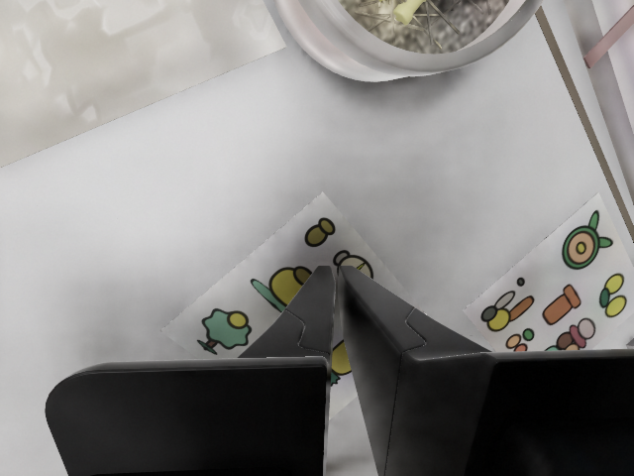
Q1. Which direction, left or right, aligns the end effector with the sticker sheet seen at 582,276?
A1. right

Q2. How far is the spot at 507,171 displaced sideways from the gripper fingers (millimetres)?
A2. right: 63 mm

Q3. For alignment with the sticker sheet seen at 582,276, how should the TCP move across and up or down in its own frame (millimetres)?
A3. right: 106 mm, then down: 15 mm

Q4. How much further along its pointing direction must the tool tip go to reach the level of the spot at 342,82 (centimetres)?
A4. 1.5 cm

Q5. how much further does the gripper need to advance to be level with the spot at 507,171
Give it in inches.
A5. 0.9 in

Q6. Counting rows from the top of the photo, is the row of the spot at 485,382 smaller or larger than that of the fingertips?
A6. larger

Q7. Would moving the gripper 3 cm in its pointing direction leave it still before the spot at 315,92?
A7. no

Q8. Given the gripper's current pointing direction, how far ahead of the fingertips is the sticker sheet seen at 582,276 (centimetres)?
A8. 2.4 cm

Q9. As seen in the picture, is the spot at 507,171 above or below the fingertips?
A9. above

